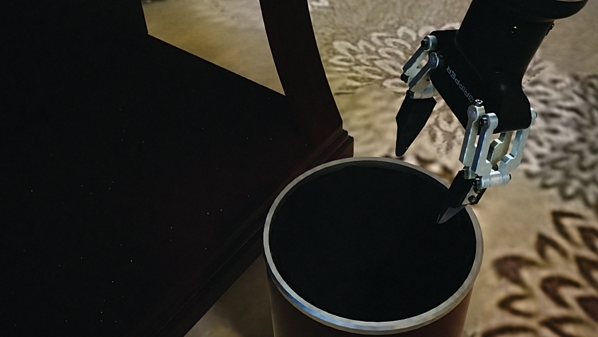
Q: Which lies at a shorter distance from the camera: pixel <32, 40> or pixel <562, 90>? Reply in plain English.
A: Of pixel <32, 40> and pixel <562, 90>, the camera is closer to pixel <32, 40>.
Q: Which lies at a shorter distance from the camera: pixel <45, 247> or pixel <113, 116>? Reply in plain English.
A: Of pixel <45, 247> and pixel <113, 116>, the camera is closer to pixel <45, 247>.
Q: Which lies at a shorter distance from the camera: pixel <229, 147> or pixel <365, 71>? Reply in plain English.
A: Of pixel <229, 147> and pixel <365, 71>, the camera is closer to pixel <229, 147>.
Q: Is pixel <497, 64> nearer than 0.2 m to the camera or not? Reply YES or NO.
A: NO
Q: Judging from the image, how far is pixel <113, 116> from pixel <32, 40>? A rough figure will do. Reply in plain English.
A: Measured in 3D, the distance from pixel <113, 116> to pixel <32, 40> is 0.16 m.
Q: Pixel <562, 90> to pixel <229, 147>, how far? A rough figure will do. Reply in plain English.
A: The real-world distance between pixel <562, 90> and pixel <229, 147> is approximately 0.61 m.
Q: How distant is pixel <365, 71> from pixel <497, 64>? A rough figure will do. Reply in plain English.
A: Pixel <497, 64> and pixel <365, 71> are 0.88 m apart.
